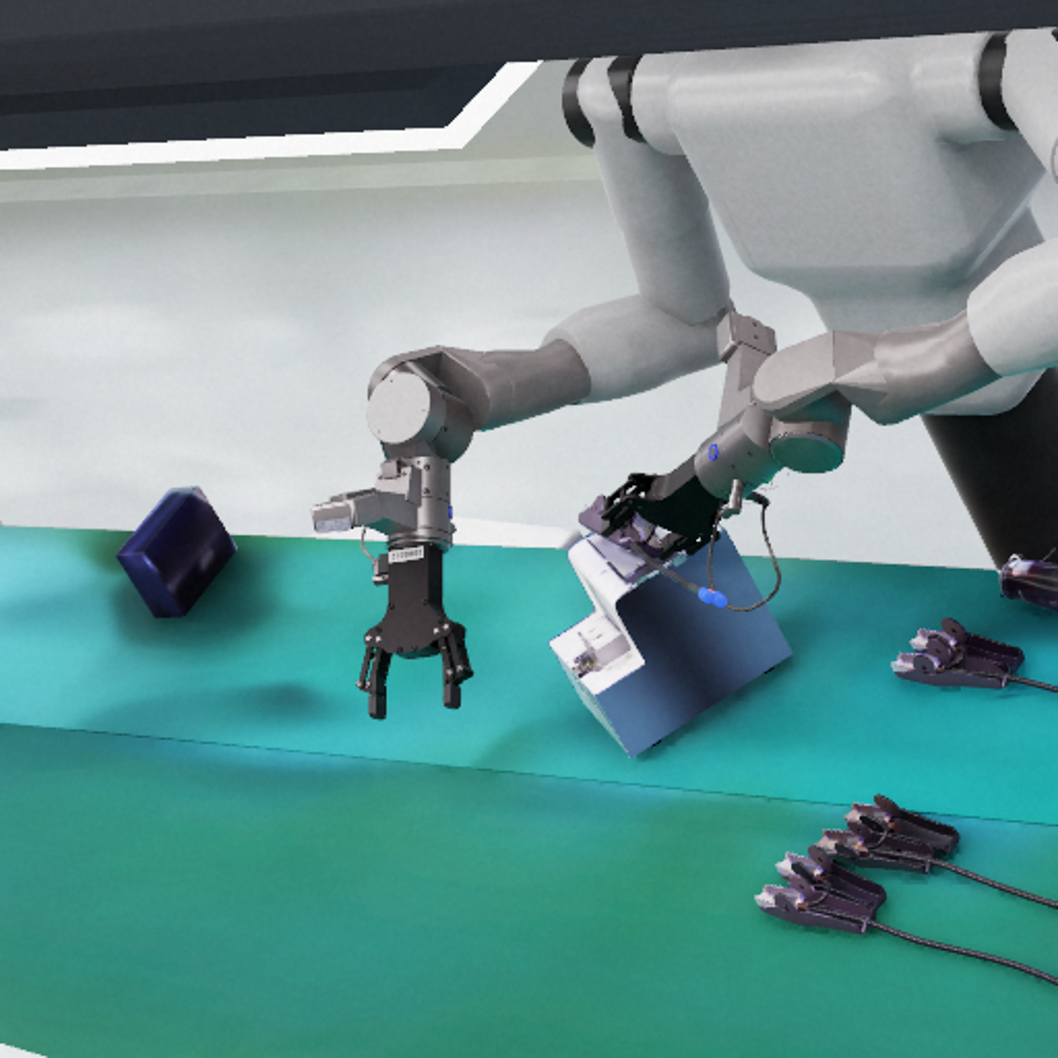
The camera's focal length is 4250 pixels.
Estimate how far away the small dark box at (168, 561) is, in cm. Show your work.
Physical span ≈ 11.8 cm
Opposite edges: (140, 597), (212, 507)
Span in the image = √((212 - 140)² + (597 - 507)²) = 115 px
Distance = focal length · physical span / span in the image = 4250 · 11.8 / 115 = 436.1 cm
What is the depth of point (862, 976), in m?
3.325
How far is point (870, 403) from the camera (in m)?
3.290
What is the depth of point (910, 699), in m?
3.591
